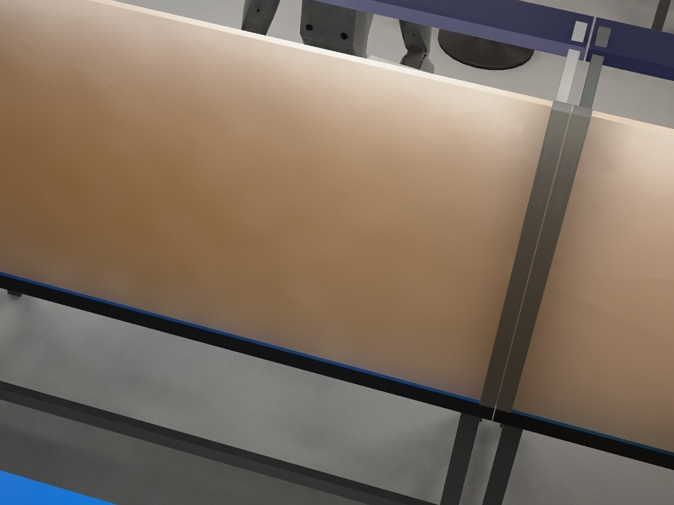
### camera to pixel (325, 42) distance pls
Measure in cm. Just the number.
410

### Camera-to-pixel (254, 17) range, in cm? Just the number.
406

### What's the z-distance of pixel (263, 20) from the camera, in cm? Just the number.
405

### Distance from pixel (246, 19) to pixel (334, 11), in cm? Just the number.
29

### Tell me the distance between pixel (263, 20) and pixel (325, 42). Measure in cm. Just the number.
22

